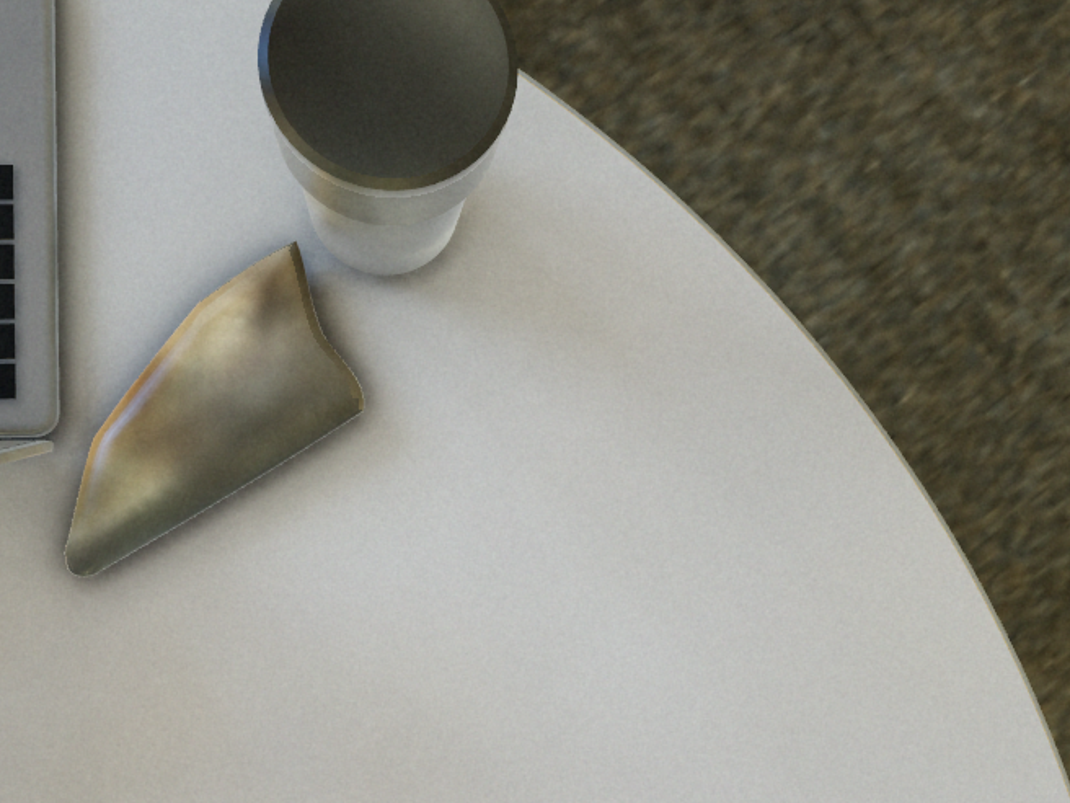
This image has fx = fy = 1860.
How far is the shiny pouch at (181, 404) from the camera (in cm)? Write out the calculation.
True size ≈ 6.7 cm
Endpoints: (153, 357), (235, 491)
Size in the image = √((235 - 153)² + (491 - 357)²) = 157 px
Depth = focal length × true size / size in the image = 1860 × 6.7 / 157 = 79.4 cm
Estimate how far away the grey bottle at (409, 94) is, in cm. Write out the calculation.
True size ≈ 8.7 cm
Endpoints: (275, 140), (516, 59)
Size in the image = √((516 - 275)² + (140 - 59)²) = 254 px
Depth = focal length × true size / size in the image = 1860 × 8.7 / 254 = 63.7 cm
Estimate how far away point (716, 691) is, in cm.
86.4
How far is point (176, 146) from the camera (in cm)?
83.1
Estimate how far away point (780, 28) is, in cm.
162.8
